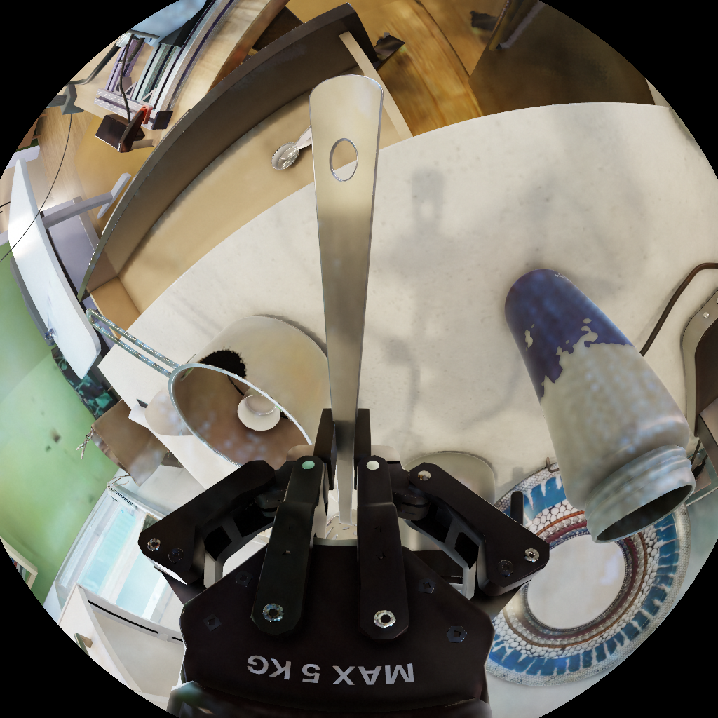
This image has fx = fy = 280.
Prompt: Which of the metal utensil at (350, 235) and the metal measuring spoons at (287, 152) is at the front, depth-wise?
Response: the metal utensil

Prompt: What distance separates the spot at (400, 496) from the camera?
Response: 9.1 centimeters

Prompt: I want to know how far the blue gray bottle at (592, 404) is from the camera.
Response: 9.0 centimeters

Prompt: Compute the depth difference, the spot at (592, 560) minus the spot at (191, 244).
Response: -20.4 centimeters

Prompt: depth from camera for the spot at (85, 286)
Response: 39.5 centimeters

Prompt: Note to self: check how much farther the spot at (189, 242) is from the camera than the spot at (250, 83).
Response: 25.4 centimeters

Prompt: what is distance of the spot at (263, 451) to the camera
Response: 32.4 centimeters

